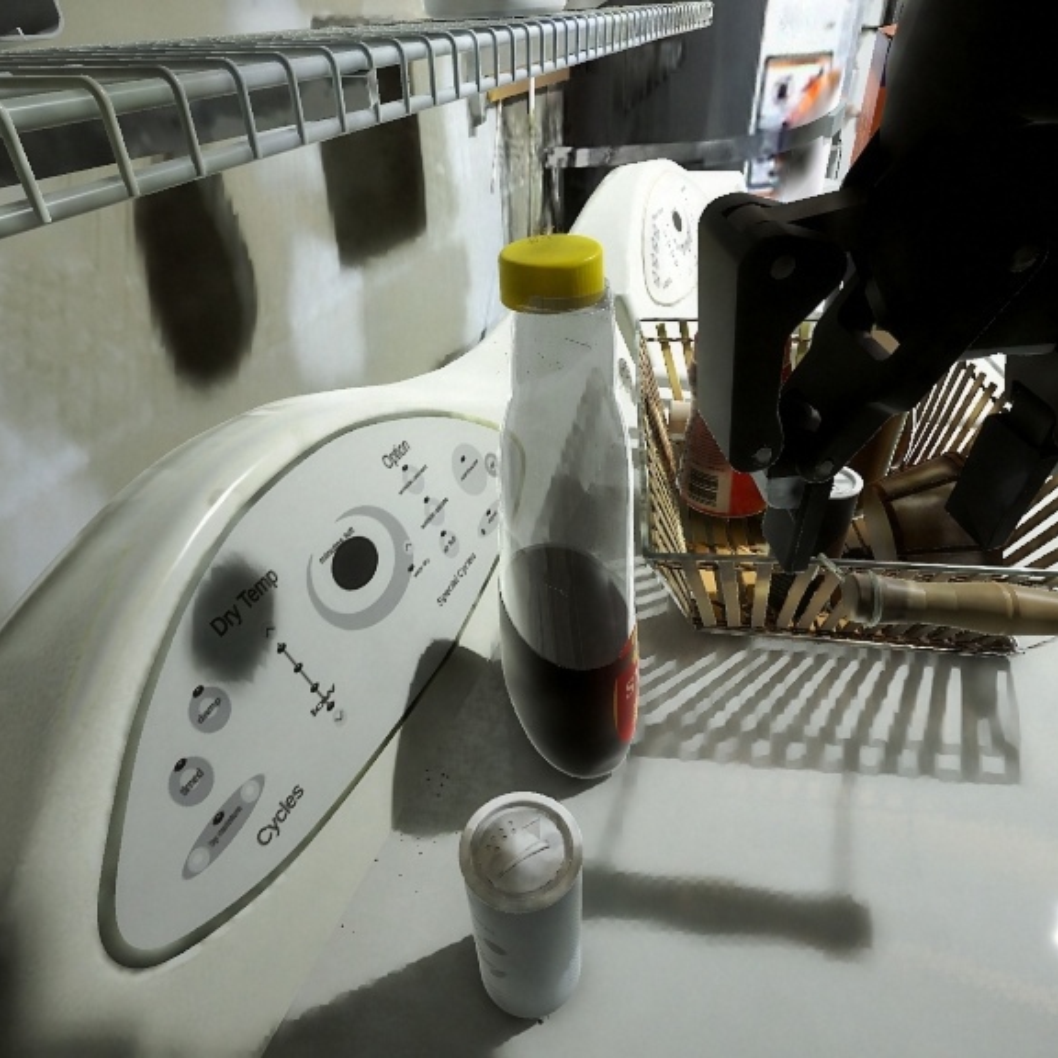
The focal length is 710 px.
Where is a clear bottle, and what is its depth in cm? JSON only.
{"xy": [570, 447], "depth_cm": 26.6}
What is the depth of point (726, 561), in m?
0.34
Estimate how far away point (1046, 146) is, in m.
0.13
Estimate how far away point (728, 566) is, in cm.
34.9
